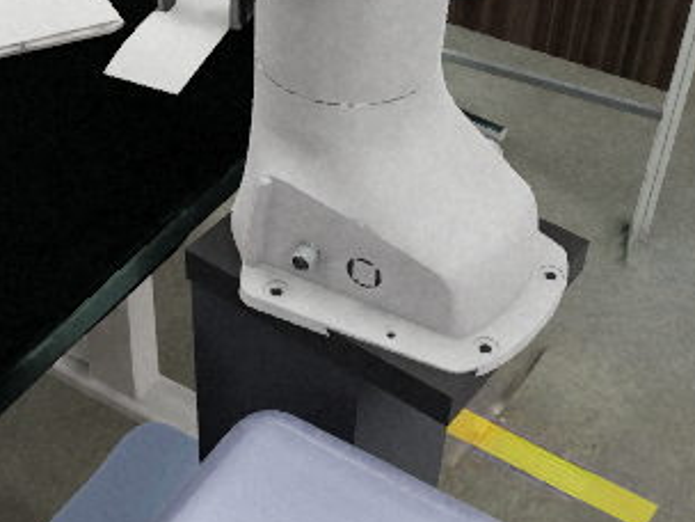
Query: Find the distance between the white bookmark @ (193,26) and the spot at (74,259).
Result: 28.5 centimeters
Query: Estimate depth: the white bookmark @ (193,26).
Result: 105.1 centimeters
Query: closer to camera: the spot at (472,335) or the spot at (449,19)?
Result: The spot at (472,335)
